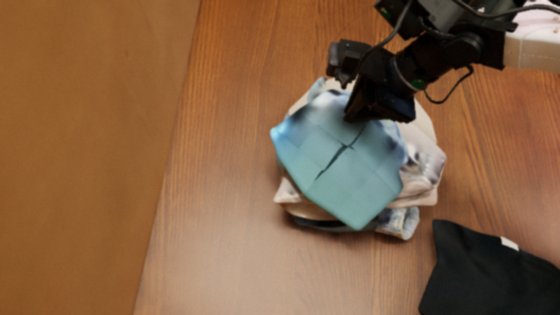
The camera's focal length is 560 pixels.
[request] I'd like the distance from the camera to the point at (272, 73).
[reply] Its depth is about 111.2 centimeters.
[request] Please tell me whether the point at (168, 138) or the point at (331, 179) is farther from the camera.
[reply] Probably the point at (168, 138).
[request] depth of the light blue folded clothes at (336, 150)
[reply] It's 82.5 centimeters away.
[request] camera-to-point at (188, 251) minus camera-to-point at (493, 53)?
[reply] It's 32.6 centimeters deeper.
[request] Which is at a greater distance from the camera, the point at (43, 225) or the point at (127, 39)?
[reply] The point at (127, 39), by depth.
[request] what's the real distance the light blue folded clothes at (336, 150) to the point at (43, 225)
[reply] Close to 40.9 centimeters.
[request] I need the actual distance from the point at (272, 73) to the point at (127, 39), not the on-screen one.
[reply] Best guess: 35.2 centimeters.
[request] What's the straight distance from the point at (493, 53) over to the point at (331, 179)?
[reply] Estimated: 31.0 centimeters.
